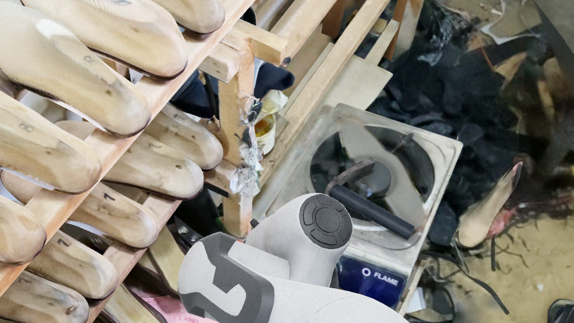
1. Give me the depth of the spot at pixel (209, 125).
(1) 1.21 metres (2) 0.85 metres
(1)
2. Quick one: depth of the spot at pixel (202, 142)?
(1) 1.12 metres (2) 2.03 metres
(1)
3. Determine whether the spot at pixel (511, 171) is positioned at a distance of less than 0.98 metres from the camera.
(1) Yes (2) No
(2)
4. Looking at this photo, what's the depth of the spot at pixel (125, 299)?
(1) 2.71 metres (2) 1.25 metres
(2)
5. closest to cam between the spot at pixel (514, 189) and the spot at pixel (376, 203)?
(1) the spot at pixel (514, 189) (2) the spot at pixel (376, 203)
(2)
6. For the log: distance between the spot at pixel (125, 299) and the spot at pixel (202, 142)?
(1) 0.31 metres (2) 0.16 metres
(1)
7. Find the depth of the spot at pixel (286, 107).
(1) 1.87 metres (2) 1.22 metres
(1)
